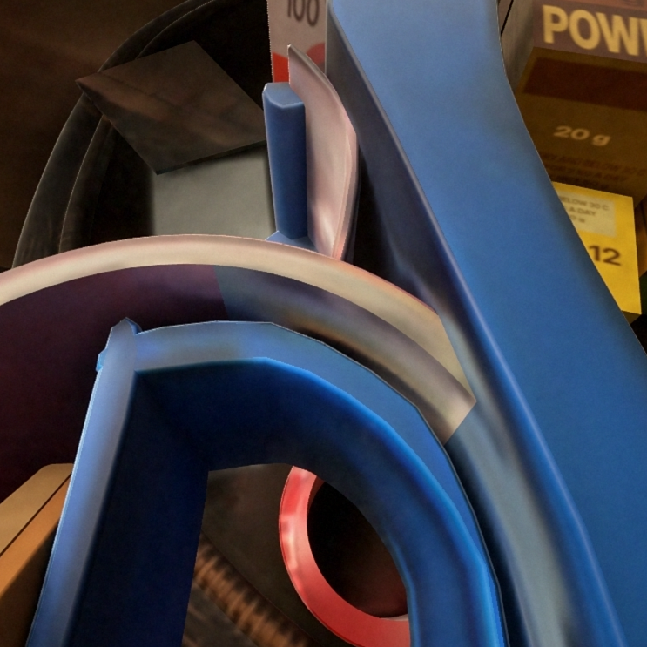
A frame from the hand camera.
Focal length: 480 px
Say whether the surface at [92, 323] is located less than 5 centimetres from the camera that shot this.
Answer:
No.
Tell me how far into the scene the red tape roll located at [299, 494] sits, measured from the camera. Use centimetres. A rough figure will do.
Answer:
22 centimetres.
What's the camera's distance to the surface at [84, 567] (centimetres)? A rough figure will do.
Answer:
5 centimetres.
